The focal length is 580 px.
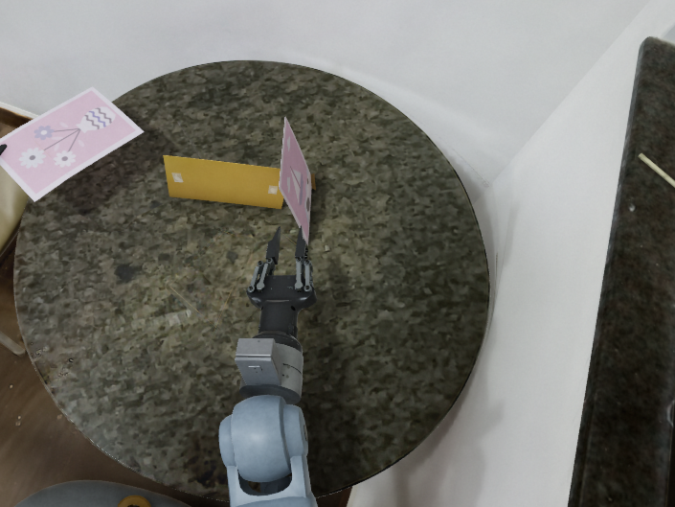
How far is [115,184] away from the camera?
0.937m

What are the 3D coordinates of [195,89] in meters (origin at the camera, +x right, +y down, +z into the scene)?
(-0.261, -0.301, 1.038)

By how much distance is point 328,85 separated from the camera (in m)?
1.097

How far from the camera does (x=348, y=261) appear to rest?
0.964 m

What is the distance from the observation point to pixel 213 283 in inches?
35.62

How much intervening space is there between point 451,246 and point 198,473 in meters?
0.540

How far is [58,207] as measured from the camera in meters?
0.903

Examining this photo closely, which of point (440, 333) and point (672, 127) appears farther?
point (440, 333)

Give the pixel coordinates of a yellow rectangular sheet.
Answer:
(248,177)

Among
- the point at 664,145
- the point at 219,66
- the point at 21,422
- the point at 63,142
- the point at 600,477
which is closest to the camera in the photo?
the point at 600,477

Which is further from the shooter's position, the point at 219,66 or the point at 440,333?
the point at 219,66

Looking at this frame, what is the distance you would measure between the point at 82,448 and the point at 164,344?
799 mm

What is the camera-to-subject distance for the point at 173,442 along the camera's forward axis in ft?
2.646

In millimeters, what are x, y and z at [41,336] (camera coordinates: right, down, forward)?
(-432, 121, 824)

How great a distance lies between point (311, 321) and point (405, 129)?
0.417m

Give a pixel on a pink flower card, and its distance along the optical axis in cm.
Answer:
[95,132], 84.3 cm

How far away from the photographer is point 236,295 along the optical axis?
0.904 meters

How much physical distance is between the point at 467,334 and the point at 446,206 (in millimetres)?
231

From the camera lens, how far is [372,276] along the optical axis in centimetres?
96.2
